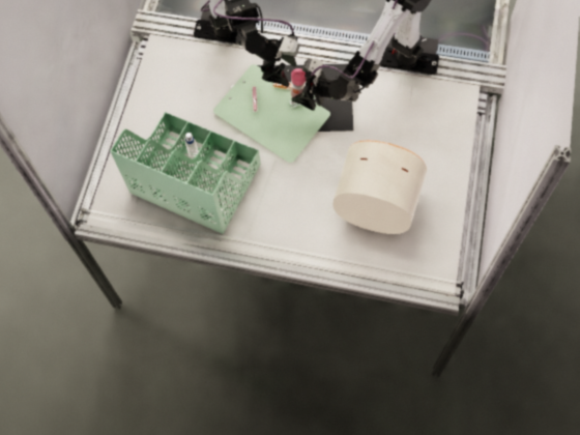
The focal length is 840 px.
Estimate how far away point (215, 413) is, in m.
3.018
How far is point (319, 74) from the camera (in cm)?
242.2
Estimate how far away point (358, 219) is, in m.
2.410
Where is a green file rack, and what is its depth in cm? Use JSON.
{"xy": [198, 196], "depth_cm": 231.4}
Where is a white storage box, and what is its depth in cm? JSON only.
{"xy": [373, 184], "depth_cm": 226.5}
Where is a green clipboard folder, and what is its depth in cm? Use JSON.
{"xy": [280, 123], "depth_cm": 264.5}
